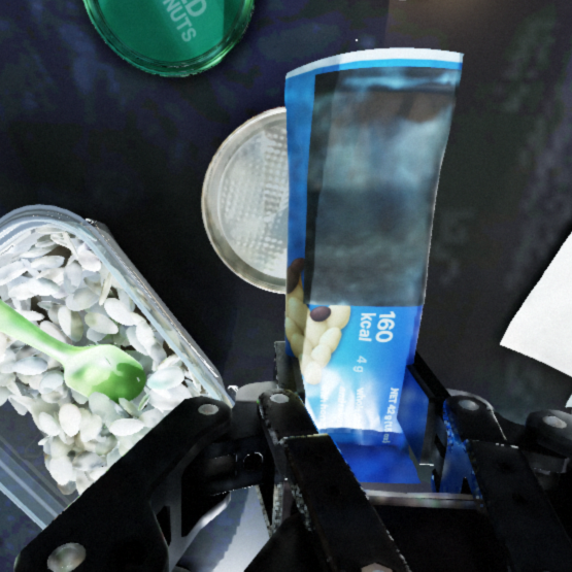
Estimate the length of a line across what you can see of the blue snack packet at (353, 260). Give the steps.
True size ≈ 4.2 cm
Edge pixels: (286, 254), (427, 268)
Size in the image = sqrt((427 - 286)^2 + (268 - 254)^2) = 142 px
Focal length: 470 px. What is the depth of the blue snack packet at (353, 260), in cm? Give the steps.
Depth = focal length * true size / size in the image = 470 * 4.2 / 142 = 13.9 cm
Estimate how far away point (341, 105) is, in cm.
13.1
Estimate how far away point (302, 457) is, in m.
0.094
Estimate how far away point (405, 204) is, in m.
0.133
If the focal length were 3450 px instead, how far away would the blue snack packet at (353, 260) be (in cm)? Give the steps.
Depth = focal length * true size / size in the image = 3450 * 4.2 / 142 = 102.0 cm
